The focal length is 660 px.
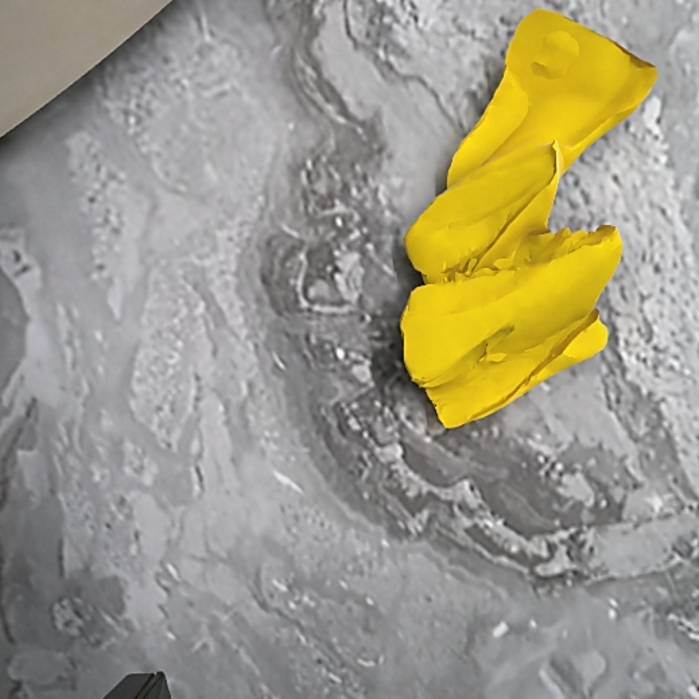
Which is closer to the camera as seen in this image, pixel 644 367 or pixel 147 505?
pixel 644 367

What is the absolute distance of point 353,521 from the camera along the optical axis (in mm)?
157

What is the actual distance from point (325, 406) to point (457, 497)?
0.04 meters

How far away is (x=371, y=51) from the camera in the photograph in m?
0.16

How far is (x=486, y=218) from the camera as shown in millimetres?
136

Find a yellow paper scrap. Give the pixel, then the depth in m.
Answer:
(480, 296), 0.136 m

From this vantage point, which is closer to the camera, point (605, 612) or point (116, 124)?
point (605, 612)

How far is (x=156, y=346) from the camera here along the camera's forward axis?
0.17 m

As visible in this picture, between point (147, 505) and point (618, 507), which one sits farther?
point (147, 505)

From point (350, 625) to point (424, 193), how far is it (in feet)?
0.34

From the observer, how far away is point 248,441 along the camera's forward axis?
16.2 centimetres

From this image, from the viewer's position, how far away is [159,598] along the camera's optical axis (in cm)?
16.8

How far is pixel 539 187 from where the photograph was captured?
0.13 m

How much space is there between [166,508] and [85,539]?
2.3 cm

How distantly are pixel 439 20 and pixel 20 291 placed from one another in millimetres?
123

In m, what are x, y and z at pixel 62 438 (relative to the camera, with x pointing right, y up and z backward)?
(-0.071, -0.022, -0.173)

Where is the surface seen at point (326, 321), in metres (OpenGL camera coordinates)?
(-0.005, 0.007, -0.158)

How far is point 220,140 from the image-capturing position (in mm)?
164
